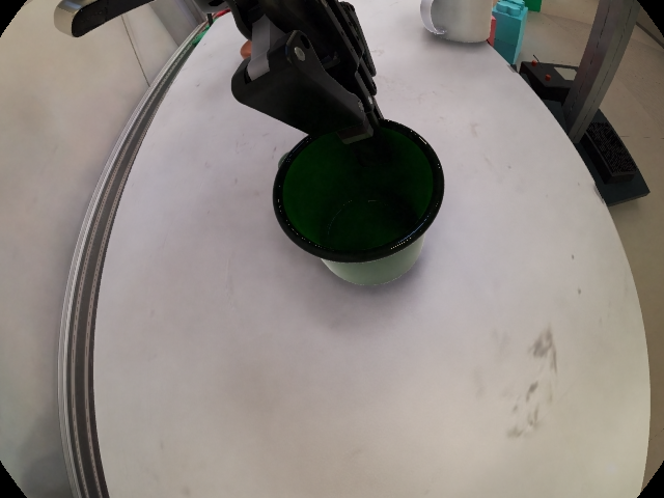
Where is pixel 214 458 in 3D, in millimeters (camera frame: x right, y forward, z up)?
(-100, 167, -178)

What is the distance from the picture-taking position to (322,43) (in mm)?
92

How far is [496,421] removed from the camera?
0.135 metres

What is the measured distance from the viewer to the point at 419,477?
5.23 inches

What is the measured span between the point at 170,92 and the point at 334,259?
0.571 m

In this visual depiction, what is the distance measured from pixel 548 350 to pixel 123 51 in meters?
1.074

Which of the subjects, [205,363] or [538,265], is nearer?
[538,265]

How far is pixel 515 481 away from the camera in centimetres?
11.0

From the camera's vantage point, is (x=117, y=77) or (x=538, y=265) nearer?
(x=538, y=265)

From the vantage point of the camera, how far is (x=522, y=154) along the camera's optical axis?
0.659ft

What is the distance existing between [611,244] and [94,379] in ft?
1.917

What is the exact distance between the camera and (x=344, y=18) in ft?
0.337

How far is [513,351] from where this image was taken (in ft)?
0.493

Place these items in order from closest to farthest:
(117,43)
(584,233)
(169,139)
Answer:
1. (584,233)
2. (169,139)
3. (117,43)

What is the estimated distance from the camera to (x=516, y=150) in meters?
0.204

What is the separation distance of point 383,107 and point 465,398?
27.7 centimetres

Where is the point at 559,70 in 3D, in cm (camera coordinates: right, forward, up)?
(83.4, 58.5, 65.6)
